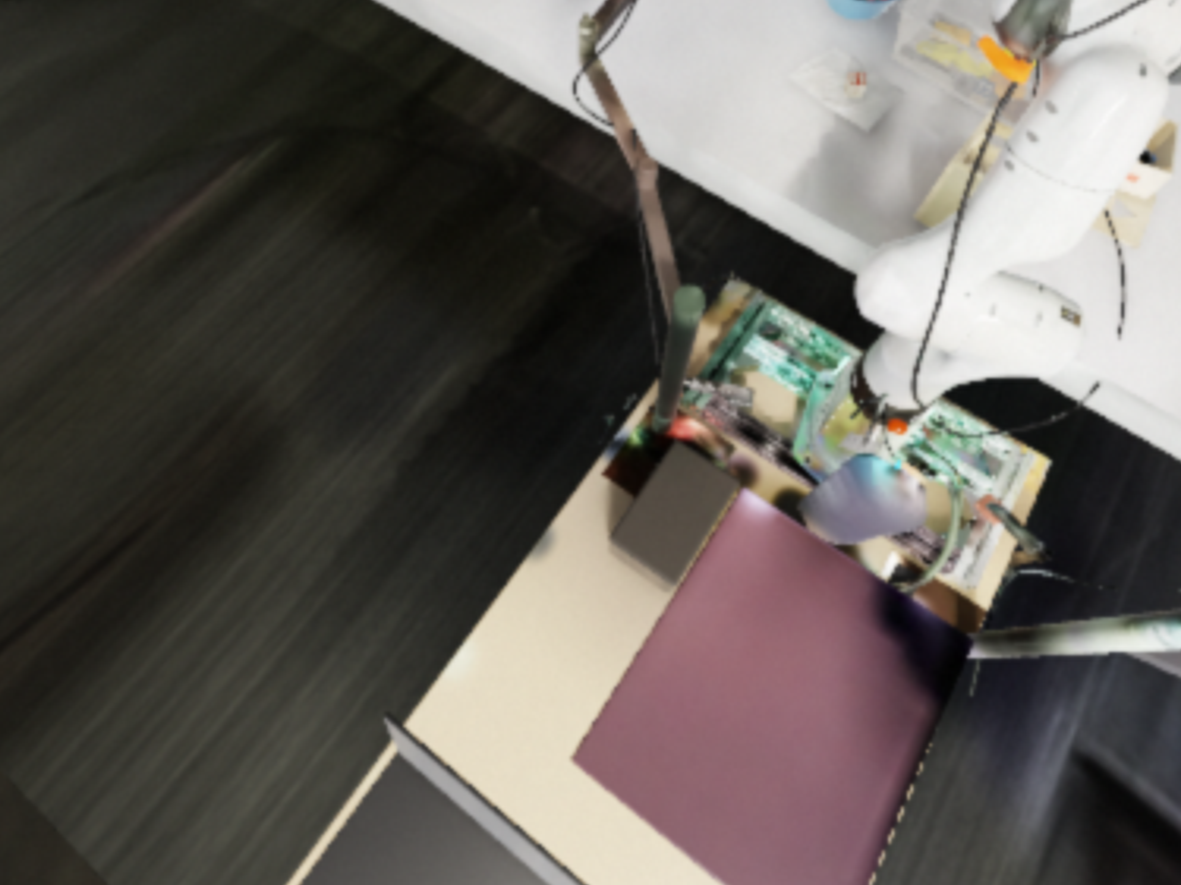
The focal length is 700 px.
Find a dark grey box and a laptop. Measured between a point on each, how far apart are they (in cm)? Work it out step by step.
Dark grey box: at (650, 530), depth ≈ 96.5 cm
Laptop: at (401, 855), depth ≈ 86.7 cm
Gap across the image ≈ 48.5 cm
Depth gap = 96.5 − 86.7 = 9.8 cm
Total distance = √(gap across the image² + depth gap²) = √(48.5² + 9.8²) = 49.5 cm
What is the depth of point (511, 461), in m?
2.071
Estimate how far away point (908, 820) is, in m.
1.717
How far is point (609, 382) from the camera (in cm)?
218.3
